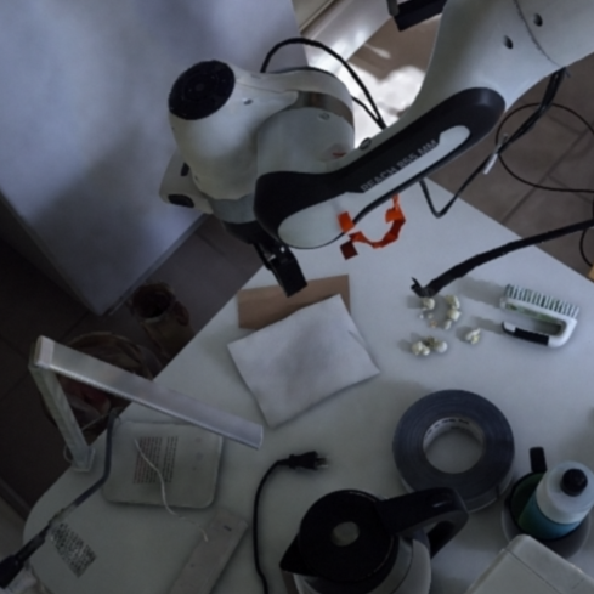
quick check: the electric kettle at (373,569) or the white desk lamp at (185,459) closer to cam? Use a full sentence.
The electric kettle at (373,569) and the white desk lamp at (185,459) differ in depth, and the closer of them is the electric kettle.
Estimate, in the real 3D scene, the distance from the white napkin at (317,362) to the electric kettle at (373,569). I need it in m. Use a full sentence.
The estimated distance from the electric kettle at (373,569) to the white napkin at (317,362) is 0.41 meters.
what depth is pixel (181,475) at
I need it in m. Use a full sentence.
From the lens, pixel (181,475) is about 1.44 meters away.
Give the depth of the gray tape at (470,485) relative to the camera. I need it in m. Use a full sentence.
The distance from the camera to the gray tape at (470,485) is 1.32 meters.
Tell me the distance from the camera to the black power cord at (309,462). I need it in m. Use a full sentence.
The black power cord at (309,462) has a depth from the camera of 1.41 meters.
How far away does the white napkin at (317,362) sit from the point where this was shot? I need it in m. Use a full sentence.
The scene depth at the white napkin at (317,362) is 1.48 meters.
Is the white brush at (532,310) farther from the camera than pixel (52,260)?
no
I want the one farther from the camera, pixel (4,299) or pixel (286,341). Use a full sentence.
As for pixel (4,299) and pixel (286,341), the farther away is pixel (4,299).
